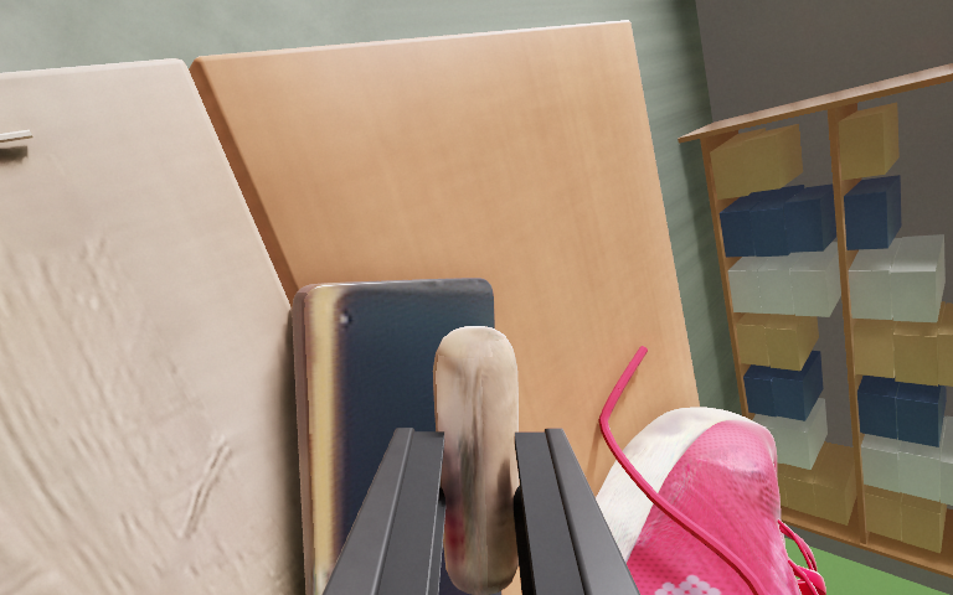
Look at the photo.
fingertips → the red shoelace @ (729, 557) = 142 mm
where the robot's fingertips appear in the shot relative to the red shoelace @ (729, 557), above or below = above
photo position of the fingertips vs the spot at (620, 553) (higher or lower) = higher
